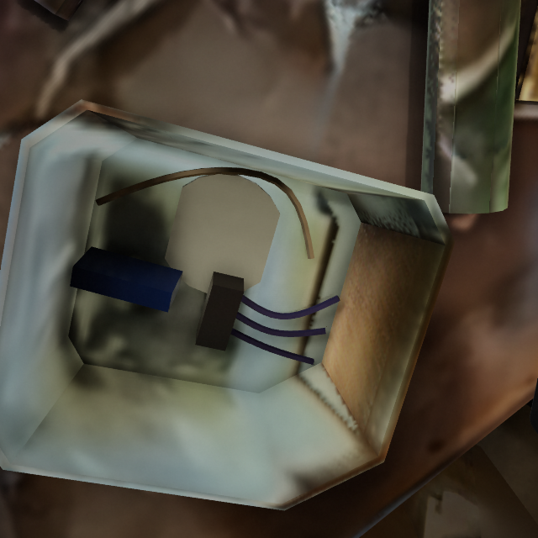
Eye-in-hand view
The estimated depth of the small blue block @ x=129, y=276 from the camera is 11.2 cm.
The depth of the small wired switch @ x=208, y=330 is 12.0 cm.
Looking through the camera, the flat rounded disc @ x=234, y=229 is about 11.8 cm away.
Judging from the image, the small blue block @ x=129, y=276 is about 1.9 cm long.
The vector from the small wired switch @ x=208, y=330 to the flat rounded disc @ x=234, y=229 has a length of 2.0 cm.
